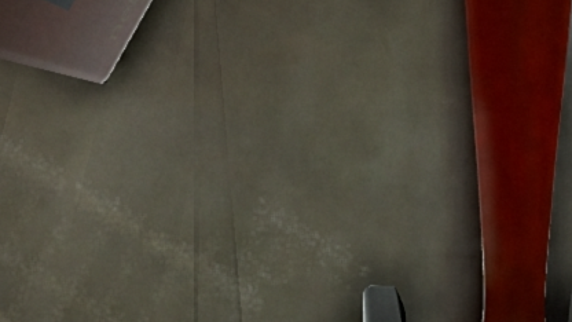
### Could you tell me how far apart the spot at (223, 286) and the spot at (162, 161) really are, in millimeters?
about 32 millimeters

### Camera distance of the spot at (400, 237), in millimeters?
about 170 millimeters

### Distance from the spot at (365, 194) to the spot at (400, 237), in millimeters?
about 13 millimeters

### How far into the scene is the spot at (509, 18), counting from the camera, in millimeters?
about 158 millimeters

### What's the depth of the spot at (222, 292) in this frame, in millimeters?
about 174 millimeters

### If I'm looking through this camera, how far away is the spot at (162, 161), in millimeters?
about 176 millimeters

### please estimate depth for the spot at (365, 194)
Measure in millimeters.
about 170 millimeters

